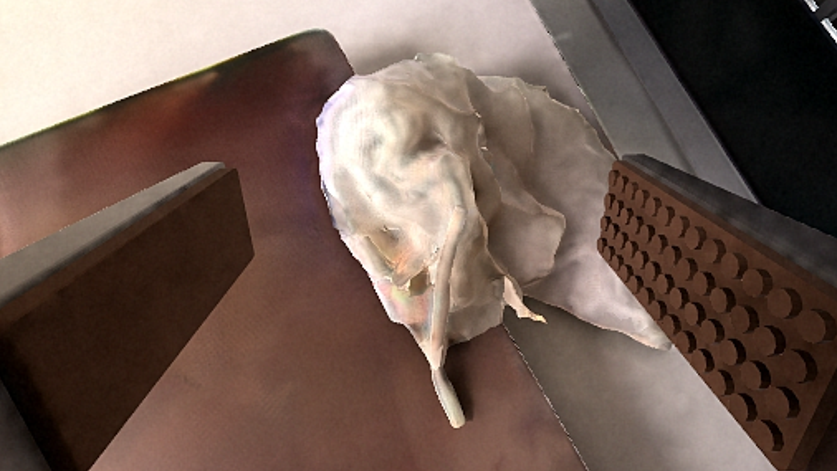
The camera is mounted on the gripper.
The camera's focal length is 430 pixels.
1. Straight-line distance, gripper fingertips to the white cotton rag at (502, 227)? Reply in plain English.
Straight-line range from the fingertips to the white cotton rag: 2.4 in.
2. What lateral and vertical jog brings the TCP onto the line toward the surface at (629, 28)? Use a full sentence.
Lining up the fingers on the surface at (629, 28) means moving them 3.9 in to the right and 1.4 in up.
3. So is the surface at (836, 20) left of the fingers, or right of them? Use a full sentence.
To line up with the surface at (836, 20), the gripper must shift right.
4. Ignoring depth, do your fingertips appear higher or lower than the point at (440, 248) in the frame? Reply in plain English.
In the frame, the fingertips appear higher than the point at (440, 248).
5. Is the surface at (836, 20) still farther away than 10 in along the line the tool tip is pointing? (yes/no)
no
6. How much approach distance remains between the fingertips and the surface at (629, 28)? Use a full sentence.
The axial distance from the jaws to the surface at (629, 28) is 5.5 in.
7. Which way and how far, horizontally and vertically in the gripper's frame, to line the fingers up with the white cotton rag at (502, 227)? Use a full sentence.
To line the gripper up with the white cotton rag at (502, 227) in its own frame, it should move 1.1 in to the right and 1.1 in down.
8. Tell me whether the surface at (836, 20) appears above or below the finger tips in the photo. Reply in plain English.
In the photo, the surface at (836, 20) is above the finger tips.
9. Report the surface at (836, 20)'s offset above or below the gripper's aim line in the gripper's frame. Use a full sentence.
Looking through the wrist camera, the vertical separation between the gripper's forward line and the surface at (836, 20) is 1.6 in up.
